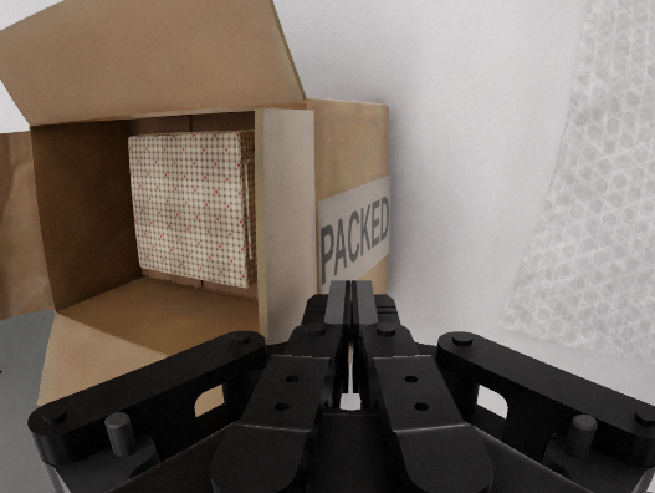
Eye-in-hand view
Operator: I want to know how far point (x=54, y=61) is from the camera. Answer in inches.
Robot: 8.3 inches
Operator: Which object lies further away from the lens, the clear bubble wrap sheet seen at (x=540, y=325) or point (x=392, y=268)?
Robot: point (x=392, y=268)
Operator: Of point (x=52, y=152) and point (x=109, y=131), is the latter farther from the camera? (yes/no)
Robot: yes
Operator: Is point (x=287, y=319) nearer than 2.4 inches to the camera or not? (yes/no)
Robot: no
